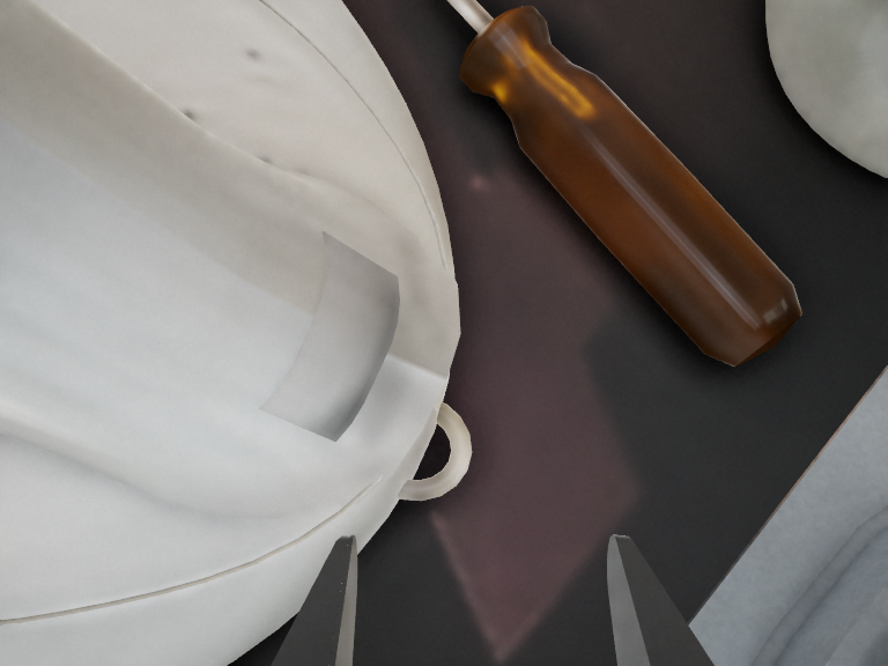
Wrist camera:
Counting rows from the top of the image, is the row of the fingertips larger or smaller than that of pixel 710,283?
larger

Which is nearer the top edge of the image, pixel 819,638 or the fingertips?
the fingertips

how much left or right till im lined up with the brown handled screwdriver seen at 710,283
right 53 millimeters

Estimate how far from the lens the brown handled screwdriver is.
199 millimeters

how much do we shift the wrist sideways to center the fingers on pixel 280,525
left 34 millimeters

